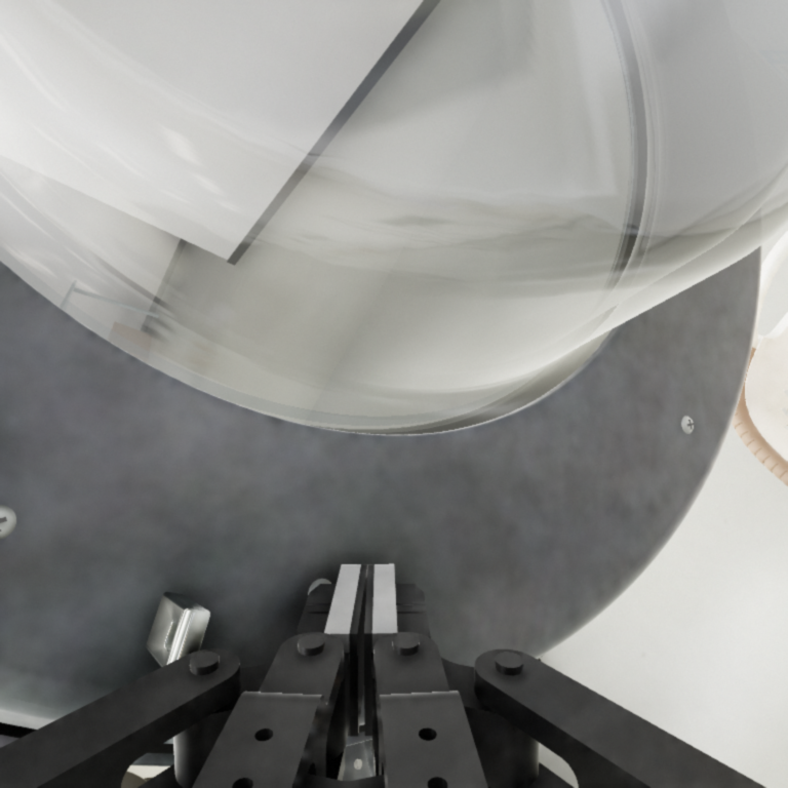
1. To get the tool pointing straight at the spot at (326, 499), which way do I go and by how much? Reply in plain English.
0.012 metres to the left and 0.024 metres up, then it's aligned.
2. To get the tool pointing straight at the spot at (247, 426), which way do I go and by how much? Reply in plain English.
0.031 metres to the left and 0.045 metres up, then it's aligned.
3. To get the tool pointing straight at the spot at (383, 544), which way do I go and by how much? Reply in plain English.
0.003 metres to the right and 0.009 metres up, then it's aligned.
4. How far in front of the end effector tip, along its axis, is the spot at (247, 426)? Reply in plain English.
Still 0.010 metres.
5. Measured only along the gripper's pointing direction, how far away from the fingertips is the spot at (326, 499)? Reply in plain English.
The spot at (326, 499) is 0.016 metres ahead.
